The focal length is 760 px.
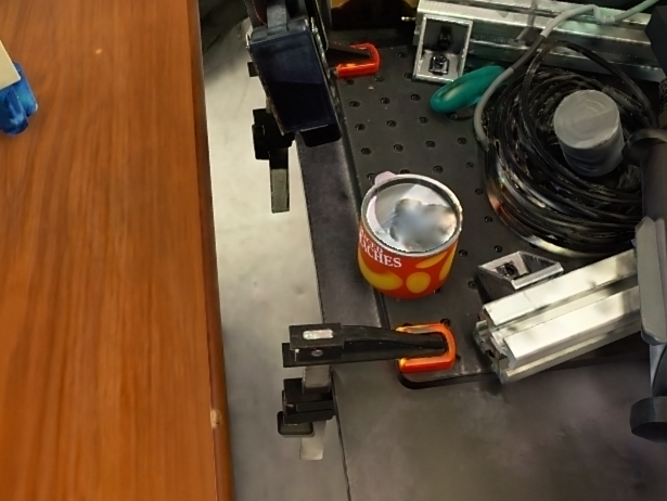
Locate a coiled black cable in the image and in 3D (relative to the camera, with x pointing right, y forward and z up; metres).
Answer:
(560, 218), at (0.154, 0.521, 0.022)

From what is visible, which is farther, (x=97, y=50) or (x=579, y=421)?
(x=97, y=50)

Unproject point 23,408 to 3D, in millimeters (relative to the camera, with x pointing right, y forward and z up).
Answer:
(-178, 438, -90)

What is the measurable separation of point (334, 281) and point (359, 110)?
15.2 cm

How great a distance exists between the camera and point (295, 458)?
1.194 meters

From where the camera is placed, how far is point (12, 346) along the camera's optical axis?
45.8 cm

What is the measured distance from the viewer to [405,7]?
26.20 inches

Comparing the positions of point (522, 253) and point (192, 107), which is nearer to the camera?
point (522, 253)

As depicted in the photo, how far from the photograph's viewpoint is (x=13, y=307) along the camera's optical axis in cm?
47.2

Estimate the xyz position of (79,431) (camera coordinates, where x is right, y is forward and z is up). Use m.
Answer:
(-0.143, 0.431, -0.101)

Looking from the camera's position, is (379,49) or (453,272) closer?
(453,272)

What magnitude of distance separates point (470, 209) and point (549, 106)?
105 millimetres

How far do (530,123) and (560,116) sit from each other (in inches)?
1.18

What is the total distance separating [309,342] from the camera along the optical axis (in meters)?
0.460

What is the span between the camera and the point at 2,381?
1.464 feet

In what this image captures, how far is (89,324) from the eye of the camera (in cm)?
46.6

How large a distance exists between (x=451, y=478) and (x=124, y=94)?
0.357m

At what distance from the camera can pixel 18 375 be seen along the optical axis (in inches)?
17.64
